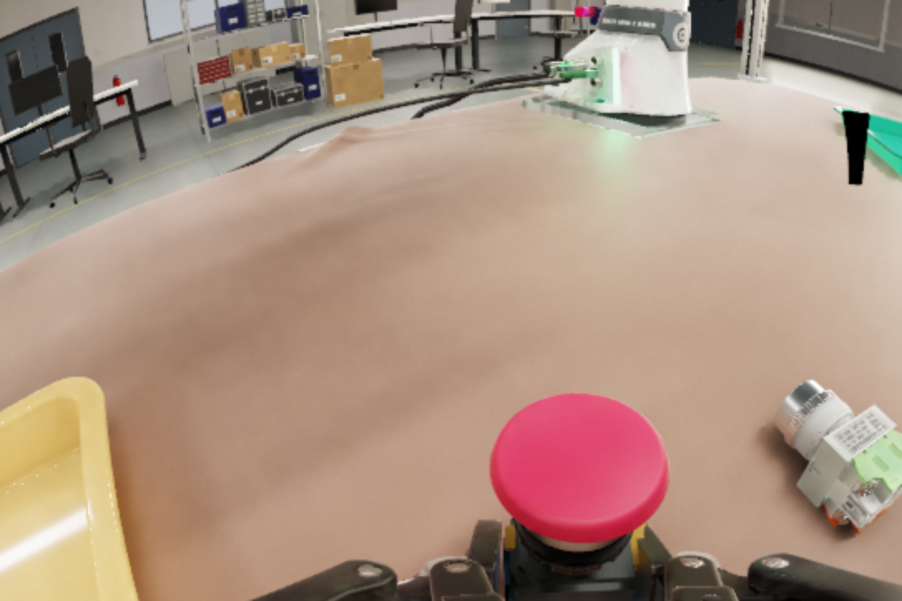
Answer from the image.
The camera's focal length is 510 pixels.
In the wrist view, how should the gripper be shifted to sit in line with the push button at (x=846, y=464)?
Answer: Depth aside, aligning with the push button at (x=846, y=464) needs a move of 102mm right and 21mm up.
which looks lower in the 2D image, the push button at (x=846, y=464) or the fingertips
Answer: The fingertips are lower in the 2D image.
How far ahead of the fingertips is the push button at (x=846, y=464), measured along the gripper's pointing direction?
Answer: Projected onto the approach axis, the distance from the fingertips to the push button at (x=846, y=464) comes to 8mm.
